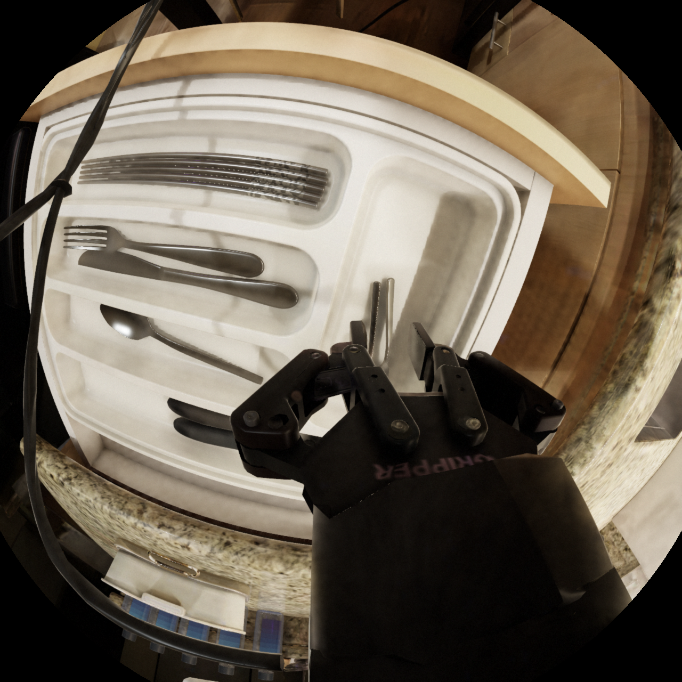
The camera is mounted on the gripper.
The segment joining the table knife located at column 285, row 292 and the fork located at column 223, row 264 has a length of 4.8 cm.
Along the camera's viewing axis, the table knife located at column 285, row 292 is 17.9 cm out.
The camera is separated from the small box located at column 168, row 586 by 16.8 cm.
